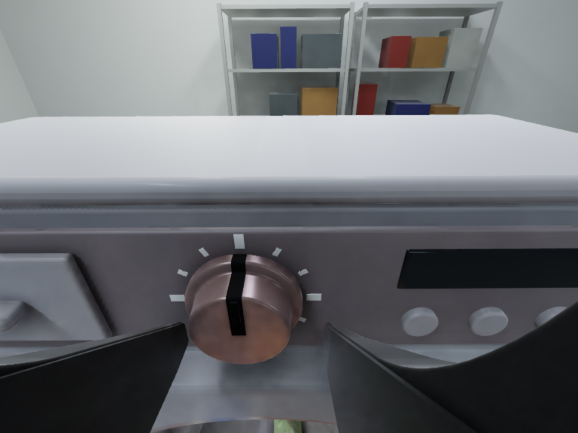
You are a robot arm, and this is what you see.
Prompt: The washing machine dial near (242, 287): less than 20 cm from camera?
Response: yes

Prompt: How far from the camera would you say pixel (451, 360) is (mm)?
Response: 134 mm

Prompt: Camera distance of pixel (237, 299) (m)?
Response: 0.090 m

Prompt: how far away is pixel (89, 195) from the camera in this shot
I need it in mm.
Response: 92 mm

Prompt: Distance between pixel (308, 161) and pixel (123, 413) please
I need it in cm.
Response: 9.9 cm

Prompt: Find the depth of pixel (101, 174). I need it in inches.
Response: 3.8 in

